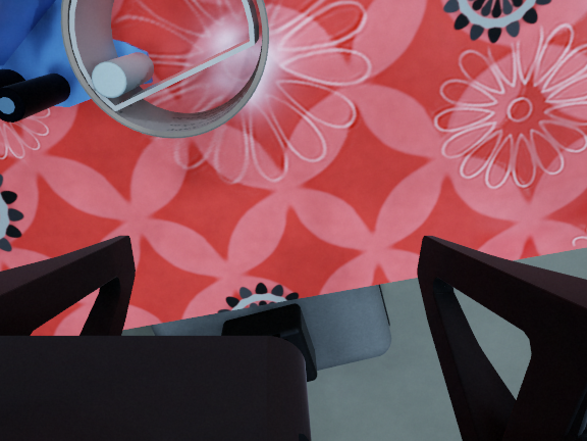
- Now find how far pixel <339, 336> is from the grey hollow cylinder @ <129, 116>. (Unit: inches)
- 32.8 inches
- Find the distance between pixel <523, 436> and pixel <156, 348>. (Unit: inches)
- 2.9 inches
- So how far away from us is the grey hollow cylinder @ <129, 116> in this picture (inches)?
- 8.2 inches
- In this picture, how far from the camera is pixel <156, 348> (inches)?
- 2.6 inches
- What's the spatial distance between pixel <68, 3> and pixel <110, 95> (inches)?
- 1.5 inches
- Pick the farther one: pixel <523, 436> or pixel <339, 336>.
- pixel <339, 336>
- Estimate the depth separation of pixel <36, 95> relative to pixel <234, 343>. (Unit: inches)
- 5.4 inches
